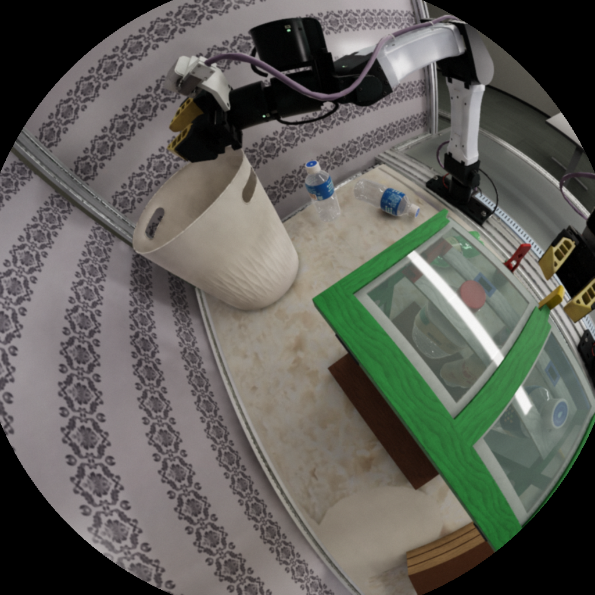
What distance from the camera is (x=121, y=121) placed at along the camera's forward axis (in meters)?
0.241

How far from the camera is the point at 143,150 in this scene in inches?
12.60

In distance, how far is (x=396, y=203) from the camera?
0.452 m

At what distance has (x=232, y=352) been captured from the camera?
50.7cm

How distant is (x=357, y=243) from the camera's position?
20.00 inches

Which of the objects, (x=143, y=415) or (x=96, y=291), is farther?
(x=96, y=291)

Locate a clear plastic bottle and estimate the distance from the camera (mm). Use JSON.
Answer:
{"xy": [324, 192], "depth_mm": 462}

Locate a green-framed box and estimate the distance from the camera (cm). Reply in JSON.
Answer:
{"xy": [399, 409], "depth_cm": 11.5}

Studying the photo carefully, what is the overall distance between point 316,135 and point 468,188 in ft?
1.371

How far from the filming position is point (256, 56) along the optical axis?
0.864ft

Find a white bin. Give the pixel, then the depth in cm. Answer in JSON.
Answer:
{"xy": [221, 214], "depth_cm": 27.5}

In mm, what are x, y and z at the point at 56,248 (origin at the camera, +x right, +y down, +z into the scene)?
(-418, -85, 213)

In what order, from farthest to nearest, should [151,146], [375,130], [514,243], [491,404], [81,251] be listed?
[375,130]
[514,243]
[151,146]
[81,251]
[491,404]

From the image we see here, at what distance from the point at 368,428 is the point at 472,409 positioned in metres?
0.301

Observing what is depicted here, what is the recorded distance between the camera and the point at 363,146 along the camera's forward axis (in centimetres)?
57.6

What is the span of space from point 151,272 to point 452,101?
777mm

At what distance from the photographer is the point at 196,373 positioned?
0.437 meters

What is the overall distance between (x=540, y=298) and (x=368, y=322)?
53.8 centimetres

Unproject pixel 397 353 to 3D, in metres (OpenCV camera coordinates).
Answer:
(0.065, 0.037, 0.132)

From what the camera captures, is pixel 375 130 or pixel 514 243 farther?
pixel 375 130
